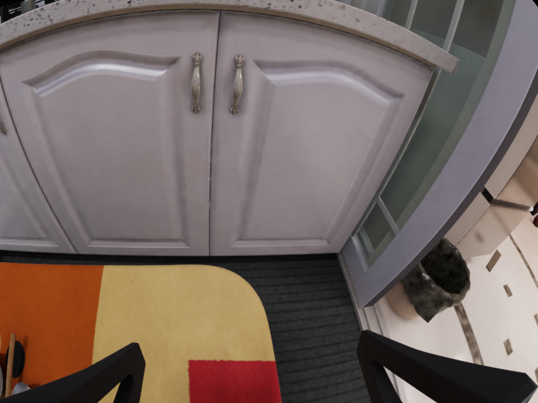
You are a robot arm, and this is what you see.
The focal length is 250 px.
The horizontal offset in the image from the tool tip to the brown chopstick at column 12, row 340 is twenty-two centimetres to the left.
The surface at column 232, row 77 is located forty-two centimetres from the end effector's fingertips.
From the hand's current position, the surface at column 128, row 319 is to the left.
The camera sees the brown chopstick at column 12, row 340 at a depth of fourteen centimetres.
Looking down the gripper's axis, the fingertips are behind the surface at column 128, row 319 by nine centimetres.
